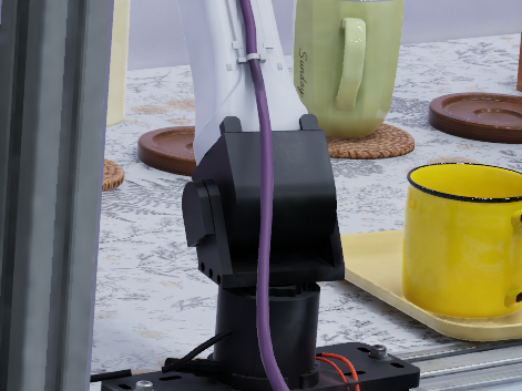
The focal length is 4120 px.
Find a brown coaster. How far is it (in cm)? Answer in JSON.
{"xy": [508, 126], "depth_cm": 321.0}
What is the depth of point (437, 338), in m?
2.697
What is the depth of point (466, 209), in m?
2.699
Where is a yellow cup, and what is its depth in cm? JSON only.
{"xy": [489, 244], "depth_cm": 270.7}
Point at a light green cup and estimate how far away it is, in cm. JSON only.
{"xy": [347, 78], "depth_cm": 309.4}
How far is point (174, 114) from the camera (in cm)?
321.3
